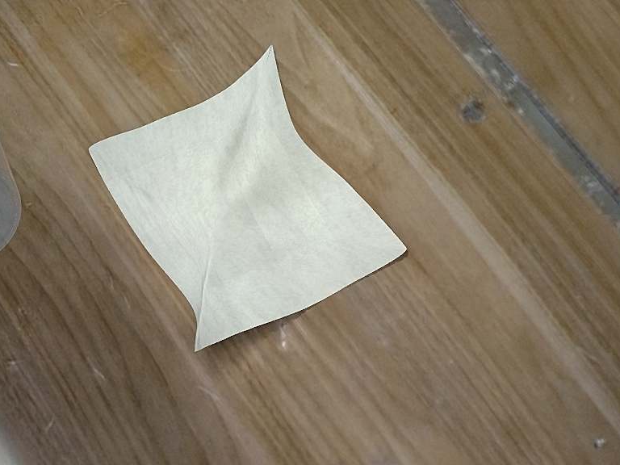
A straight line from the white tissue seen at <238, 165> to the surface at <52, 222> would be 11 cm long.
From the lens, the surface at <313, 358> is about 61 cm away.
The surface at <331, 115> has a depth from the camera of 67 cm.
The distance between the lens and the white tissue seen at <238, 165> is 65 cm.
From the viewpoint of this photo, the surface at <285, 430> is 59 cm away.
In this image, the depth of the surface at <39, 81> is roughly 67 cm.
As the crow flies, the surface at <285, 430> to the surface at <494, 441> is 11 cm.
